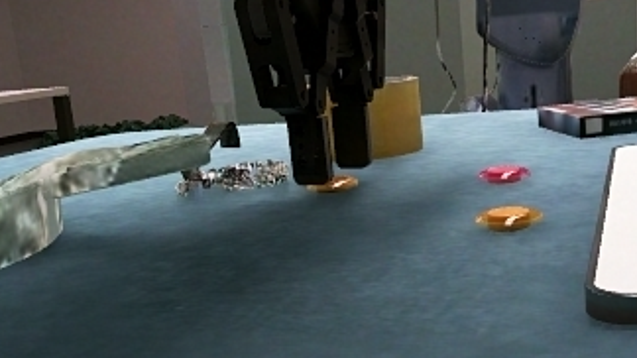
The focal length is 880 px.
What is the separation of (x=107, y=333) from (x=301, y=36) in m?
0.23

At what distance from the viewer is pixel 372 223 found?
1.385ft

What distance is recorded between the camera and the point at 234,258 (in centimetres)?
38.1

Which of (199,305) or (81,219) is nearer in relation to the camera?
(199,305)

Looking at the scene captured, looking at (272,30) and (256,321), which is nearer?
(256,321)

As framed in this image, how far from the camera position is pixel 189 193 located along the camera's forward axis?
56.5cm

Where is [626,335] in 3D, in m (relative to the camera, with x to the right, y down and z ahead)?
(0.086, 0.044, 0.239)

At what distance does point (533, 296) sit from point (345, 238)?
127 mm

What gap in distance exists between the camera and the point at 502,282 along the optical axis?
0.994 feet

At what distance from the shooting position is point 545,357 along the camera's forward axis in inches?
9.08

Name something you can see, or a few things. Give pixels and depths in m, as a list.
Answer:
- orange whiteboard magnet [516, 213]: 0.378 m

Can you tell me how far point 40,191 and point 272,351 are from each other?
8.61 inches

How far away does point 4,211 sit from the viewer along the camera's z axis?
16.19 inches

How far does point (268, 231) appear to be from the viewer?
430mm

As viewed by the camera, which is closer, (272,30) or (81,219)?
(272,30)

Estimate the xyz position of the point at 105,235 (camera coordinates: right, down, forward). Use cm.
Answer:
(-10.7, 2.9, 46.2)

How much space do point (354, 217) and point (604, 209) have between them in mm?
131

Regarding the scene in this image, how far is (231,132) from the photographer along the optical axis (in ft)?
1.84
